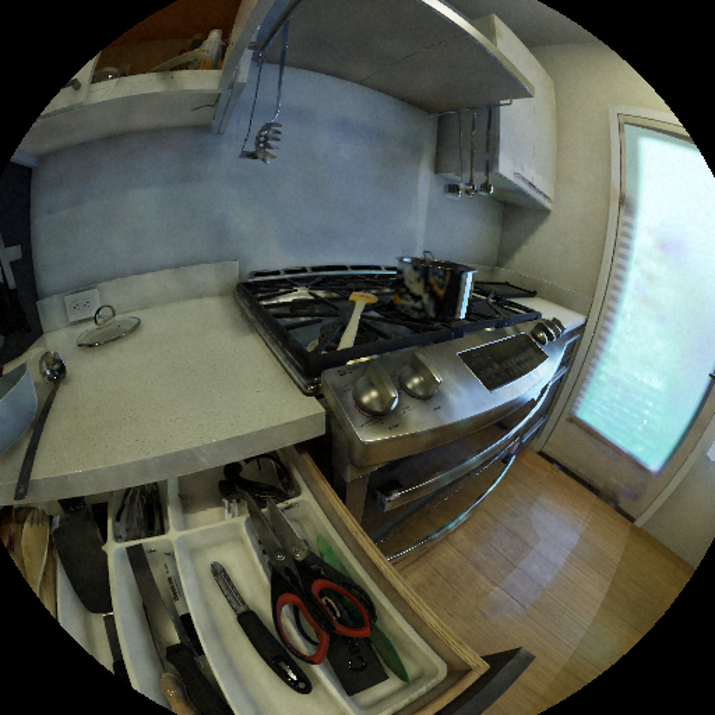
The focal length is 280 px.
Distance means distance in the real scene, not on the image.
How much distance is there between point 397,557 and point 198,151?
1175mm

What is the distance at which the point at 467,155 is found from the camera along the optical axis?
2.687ft

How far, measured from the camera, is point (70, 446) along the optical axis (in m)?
0.180

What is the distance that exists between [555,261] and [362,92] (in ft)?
4.047

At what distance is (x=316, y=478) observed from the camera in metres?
0.301

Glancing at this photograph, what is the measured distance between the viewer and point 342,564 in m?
0.257

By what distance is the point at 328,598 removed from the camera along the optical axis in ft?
0.688

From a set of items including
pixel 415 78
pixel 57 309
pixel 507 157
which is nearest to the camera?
pixel 57 309

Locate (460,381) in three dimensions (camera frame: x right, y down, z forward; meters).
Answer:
(0.150, 0.036, 0.382)

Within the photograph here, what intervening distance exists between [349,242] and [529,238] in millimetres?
1081

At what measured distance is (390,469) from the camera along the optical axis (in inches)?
14.67

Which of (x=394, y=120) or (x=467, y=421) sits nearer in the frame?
(x=467, y=421)

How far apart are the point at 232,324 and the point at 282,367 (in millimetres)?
227

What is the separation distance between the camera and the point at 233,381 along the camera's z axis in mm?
346

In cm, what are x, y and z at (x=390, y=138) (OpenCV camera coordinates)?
(12.4, -82.7, 80.9)

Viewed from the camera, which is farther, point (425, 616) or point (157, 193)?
point (157, 193)

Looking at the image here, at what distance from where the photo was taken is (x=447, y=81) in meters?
0.541
